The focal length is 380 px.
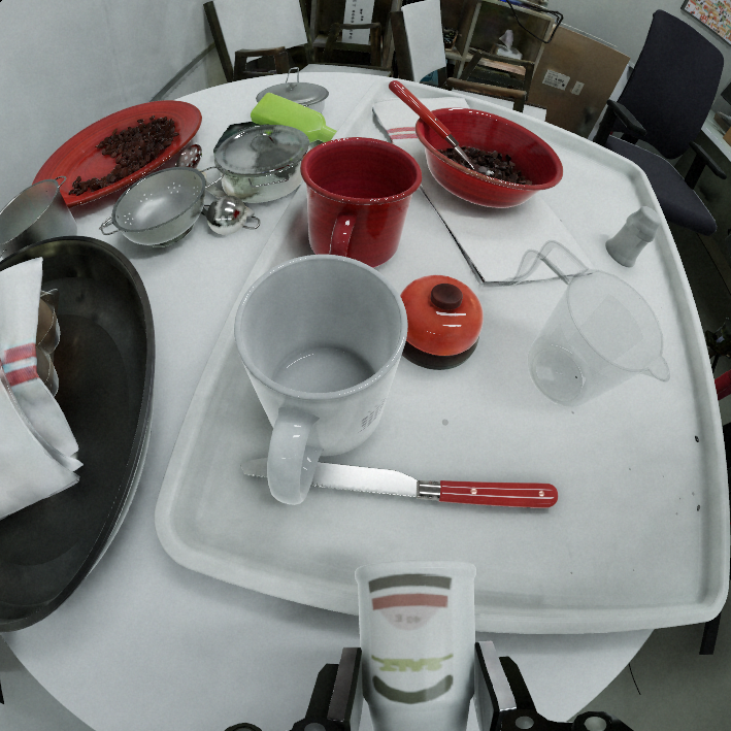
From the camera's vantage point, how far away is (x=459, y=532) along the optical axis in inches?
8.86

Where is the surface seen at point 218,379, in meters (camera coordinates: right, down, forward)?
(-0.096, 0.008, 0.239)

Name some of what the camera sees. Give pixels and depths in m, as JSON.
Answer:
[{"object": "white mug", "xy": [307, 371], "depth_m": 0.263}, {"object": "white cloth", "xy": [10, 454], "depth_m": 0.179}, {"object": "small steel colander", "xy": [157, 220], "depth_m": 0.332}, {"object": "red mug", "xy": [369, 221], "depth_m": 0.264}, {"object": "small container", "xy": [423, 677], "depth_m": 0.086}]

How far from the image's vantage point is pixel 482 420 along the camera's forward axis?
0.862 feet

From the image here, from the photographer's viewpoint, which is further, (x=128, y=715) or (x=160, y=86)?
(x=160, y=86)

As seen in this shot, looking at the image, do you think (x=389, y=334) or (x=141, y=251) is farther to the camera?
(x=141, y=251)

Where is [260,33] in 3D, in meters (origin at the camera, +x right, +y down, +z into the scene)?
(-0.457, -1.331, 1.107)

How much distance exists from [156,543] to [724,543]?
446 millimetres

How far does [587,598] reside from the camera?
20.3 cm

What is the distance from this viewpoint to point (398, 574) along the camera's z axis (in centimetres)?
10.8

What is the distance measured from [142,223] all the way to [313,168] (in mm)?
190

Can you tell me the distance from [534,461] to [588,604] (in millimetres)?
116

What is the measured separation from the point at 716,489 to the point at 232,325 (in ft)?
1.400

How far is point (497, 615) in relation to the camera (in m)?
0.181

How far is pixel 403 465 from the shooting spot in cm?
24.4

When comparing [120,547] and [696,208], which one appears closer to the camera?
[120,547]

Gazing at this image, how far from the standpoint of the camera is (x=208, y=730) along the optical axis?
153 mm

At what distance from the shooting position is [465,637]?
9.7 centimetres
